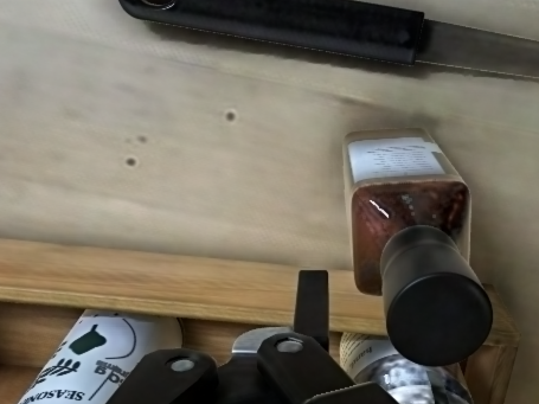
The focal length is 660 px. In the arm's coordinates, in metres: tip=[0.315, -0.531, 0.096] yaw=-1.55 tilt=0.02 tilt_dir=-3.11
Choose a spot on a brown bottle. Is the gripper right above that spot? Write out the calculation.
Brown bottle: at (410, 181)
Going straight down, the gripper lands at: (413, 228)
Error right in the image ≈ -0.002 m
Error up in the image ≈ 0.016 m
Image right, in the arm's axes = (cos(yaw), sin(yaw)) = (cos(-1.55), sin(-1.55)) = (0.021, -1.000)
Image up, in the arm's axes = (-sin(yaw), cos(yaw)) = (1.000, 0.021)
Move = error right × image right + error up × image up = -0.002 × (0.021, -1.000) + 0.016 × (1.000, 0.021) = (0.016, 0.002) m
Target = tip + move = (0.315, -0.531) + (0.016, 0.002) = (0.331, -0.529) m
Length of the move = √(0.016² + 0.002²) = 0.016 m
Lined up (within 0.02 m)? 0.016 < 0.02, so yes
